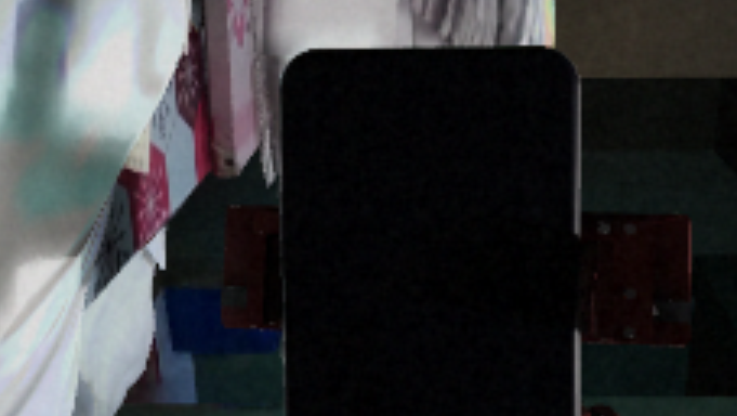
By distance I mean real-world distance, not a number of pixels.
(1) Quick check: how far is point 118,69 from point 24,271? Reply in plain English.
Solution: Measured point to point, point 118,69 and point 24,271 are 6.6 cm apart.
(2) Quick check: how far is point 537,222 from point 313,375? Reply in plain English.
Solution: Measured point to point, point 537,222 and point 313,375 are 6.5 cm apart.
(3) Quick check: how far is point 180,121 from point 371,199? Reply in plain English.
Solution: Measured point to point, point 180,121 and point 371,199 are 59.8 cm apart.
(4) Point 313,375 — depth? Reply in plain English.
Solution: From the lens, point 313,375 is about 19.4 cm away.
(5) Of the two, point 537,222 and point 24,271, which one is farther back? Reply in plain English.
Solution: Of point 537,222 and point 24,271, the one sitting further away is point 24,271.
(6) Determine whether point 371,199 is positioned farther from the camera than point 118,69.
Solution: no
